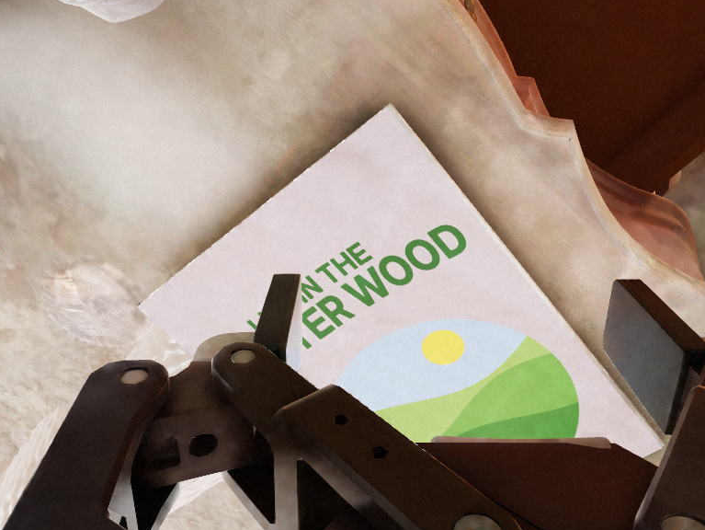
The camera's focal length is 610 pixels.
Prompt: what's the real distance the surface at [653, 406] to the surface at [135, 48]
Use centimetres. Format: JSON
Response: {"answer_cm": 24.1}

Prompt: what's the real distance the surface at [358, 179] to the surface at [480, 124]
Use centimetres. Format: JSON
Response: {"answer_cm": 5.7}

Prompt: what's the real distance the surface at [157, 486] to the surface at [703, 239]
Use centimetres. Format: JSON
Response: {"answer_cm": 74.4}

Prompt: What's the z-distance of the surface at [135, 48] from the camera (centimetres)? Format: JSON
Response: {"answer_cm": 26.5}

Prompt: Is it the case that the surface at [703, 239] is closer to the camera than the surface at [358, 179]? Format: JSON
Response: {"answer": false}

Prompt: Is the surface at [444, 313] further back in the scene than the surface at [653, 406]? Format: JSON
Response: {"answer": true}

